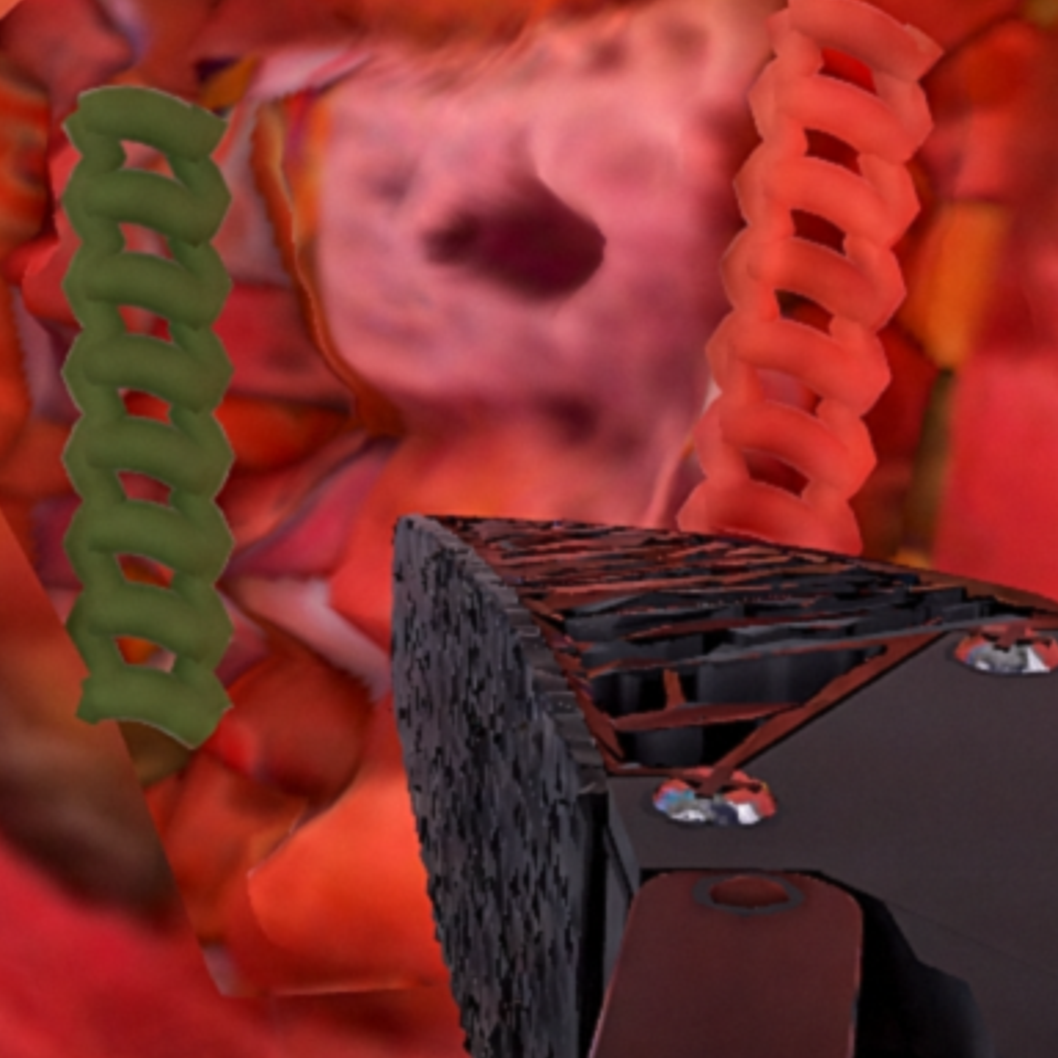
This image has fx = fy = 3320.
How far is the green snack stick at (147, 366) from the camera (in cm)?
25.6
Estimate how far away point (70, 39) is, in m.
0.277
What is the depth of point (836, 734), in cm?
13.6
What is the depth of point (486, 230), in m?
0.270
